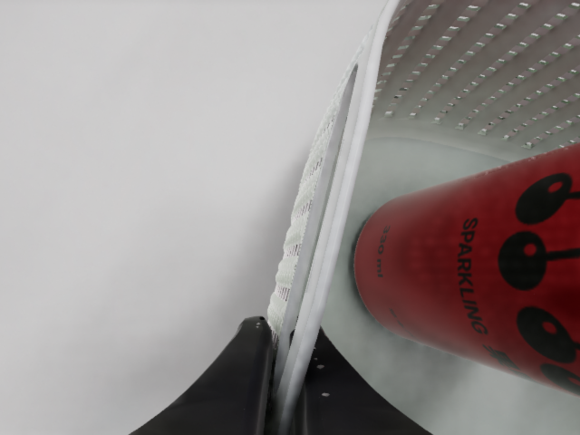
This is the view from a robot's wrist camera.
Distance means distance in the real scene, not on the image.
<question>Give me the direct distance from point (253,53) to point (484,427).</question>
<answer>0.19 metres</answer>
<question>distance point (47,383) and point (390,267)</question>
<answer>0.16 metres</answer>
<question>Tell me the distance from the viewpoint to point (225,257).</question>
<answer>0.22 metres</answer>
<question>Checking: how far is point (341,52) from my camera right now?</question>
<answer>0.24 metres</answer>
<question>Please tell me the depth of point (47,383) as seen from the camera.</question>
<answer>0.21 metres</answer>
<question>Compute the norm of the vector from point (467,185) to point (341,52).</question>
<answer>0.13 metres</answer>
